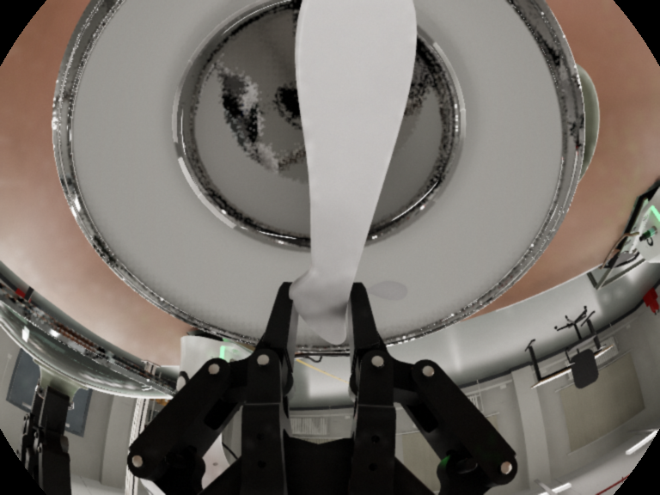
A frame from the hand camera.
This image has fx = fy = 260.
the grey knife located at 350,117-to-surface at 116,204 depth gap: 2.2 in
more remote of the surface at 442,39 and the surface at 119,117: The surface at 442,39
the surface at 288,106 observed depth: 6.3 in
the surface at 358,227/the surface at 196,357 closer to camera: The surface at 358,227
